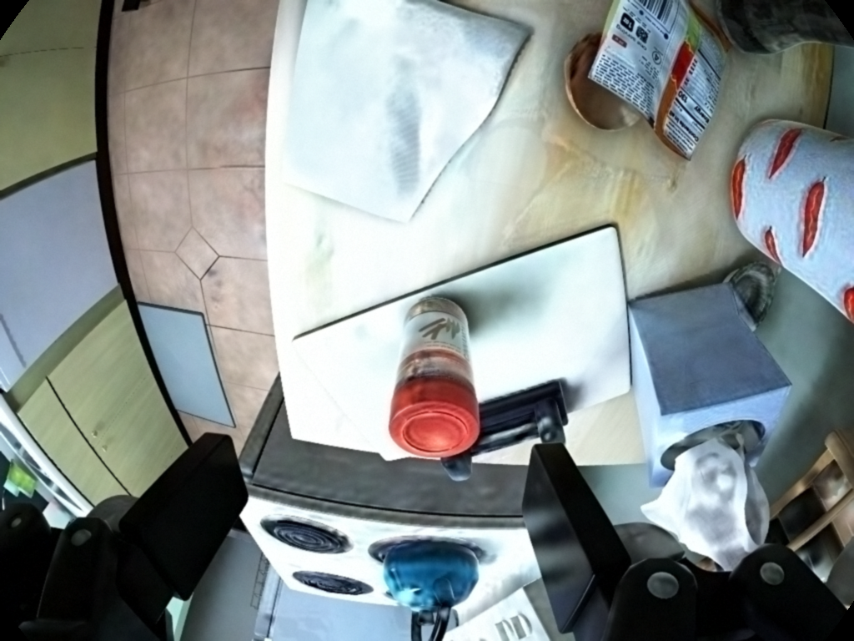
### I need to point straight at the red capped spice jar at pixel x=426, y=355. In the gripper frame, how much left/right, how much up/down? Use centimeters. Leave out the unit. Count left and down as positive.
-1.2, 1.8

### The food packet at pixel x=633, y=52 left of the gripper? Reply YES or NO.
NO

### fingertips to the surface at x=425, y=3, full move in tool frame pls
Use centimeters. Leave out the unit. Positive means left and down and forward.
-1.1, -21.1, 12.7

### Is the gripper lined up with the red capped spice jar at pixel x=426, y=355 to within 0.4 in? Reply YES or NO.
NO

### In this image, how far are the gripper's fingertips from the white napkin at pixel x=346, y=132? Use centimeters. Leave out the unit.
21.2

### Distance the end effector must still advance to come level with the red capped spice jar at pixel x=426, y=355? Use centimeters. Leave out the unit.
13.6

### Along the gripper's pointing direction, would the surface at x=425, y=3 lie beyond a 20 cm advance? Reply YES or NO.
NO

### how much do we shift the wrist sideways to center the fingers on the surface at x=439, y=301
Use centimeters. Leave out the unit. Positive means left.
-2.2

